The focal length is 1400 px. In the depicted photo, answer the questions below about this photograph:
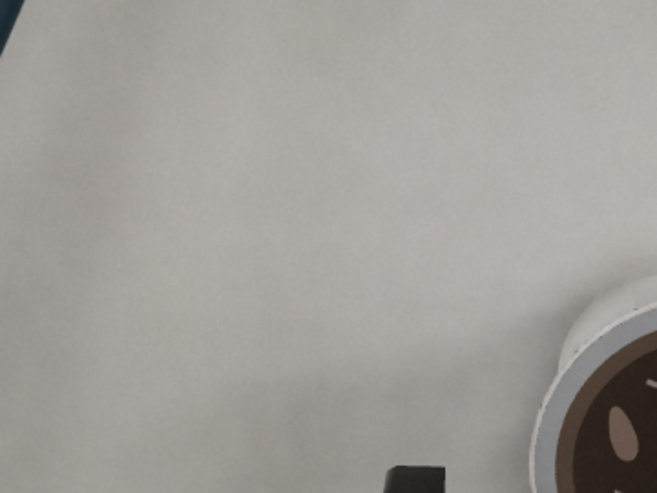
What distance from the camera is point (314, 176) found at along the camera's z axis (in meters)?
0.240

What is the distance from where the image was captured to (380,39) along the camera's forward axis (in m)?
0.235

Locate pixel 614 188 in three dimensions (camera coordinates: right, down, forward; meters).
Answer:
(0.049, -0.010, 0.236)

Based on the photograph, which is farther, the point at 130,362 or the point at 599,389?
the point at 130,362

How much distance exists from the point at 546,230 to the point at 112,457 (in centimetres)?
8.8

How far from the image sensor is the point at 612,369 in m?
0.196

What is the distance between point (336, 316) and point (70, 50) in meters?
0.064

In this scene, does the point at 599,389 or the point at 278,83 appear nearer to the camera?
the point at 599,389

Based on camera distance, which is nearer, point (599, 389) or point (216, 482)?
point (599, 389)

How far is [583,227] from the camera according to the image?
23.8 centimetres

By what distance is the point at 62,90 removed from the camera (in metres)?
0.241

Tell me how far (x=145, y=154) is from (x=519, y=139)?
0.210 ft

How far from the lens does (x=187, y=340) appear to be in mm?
248

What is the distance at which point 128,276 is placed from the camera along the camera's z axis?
0.247 m

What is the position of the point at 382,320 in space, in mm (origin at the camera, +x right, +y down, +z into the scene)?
(9, 13, 244)

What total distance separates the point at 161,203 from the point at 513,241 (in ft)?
0.200

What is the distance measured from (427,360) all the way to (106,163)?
0.214 ft

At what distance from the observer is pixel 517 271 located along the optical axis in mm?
241

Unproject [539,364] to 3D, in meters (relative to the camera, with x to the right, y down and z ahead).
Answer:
(0.037, 0.021, 0.244)

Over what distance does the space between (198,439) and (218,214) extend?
41 millimetres

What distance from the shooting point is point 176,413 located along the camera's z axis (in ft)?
0.824
